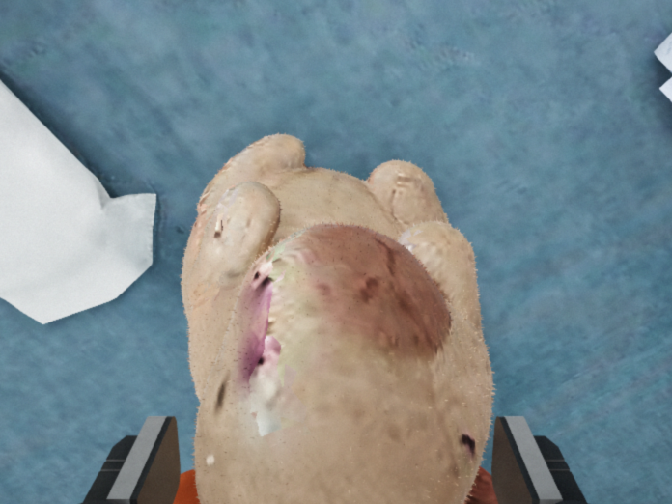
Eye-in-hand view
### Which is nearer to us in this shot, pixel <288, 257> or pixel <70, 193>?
pixel <288, 257>

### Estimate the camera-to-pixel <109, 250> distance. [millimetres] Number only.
396

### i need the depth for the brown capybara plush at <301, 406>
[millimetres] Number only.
184

